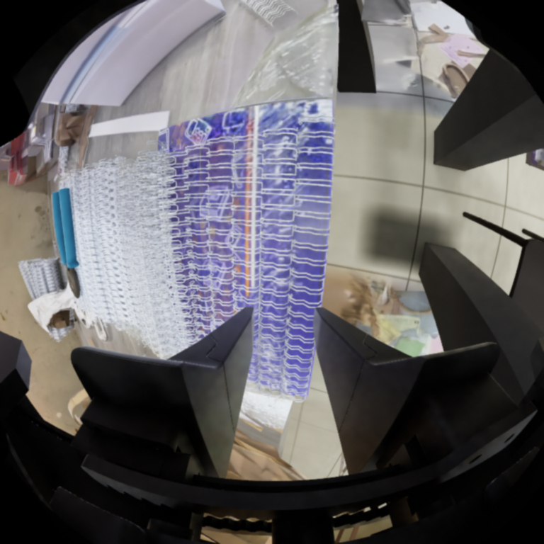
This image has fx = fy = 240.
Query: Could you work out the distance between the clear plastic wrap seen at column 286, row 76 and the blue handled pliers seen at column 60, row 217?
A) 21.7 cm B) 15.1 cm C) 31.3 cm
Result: C) 31.3 cm
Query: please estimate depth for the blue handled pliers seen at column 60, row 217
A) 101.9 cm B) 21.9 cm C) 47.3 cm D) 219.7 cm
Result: B) 21.9 cm
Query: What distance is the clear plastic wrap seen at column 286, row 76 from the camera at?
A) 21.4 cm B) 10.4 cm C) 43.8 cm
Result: B) 10.4 cm
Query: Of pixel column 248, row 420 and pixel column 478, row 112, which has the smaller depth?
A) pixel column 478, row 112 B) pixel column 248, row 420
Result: B) pixel column 248, row 420
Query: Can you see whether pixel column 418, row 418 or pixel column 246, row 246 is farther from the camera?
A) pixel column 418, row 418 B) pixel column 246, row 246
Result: B) pixel column 246, row 246
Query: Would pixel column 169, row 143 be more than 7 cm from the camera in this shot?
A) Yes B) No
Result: A) Yes
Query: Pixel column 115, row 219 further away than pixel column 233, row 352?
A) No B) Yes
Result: B) Yes
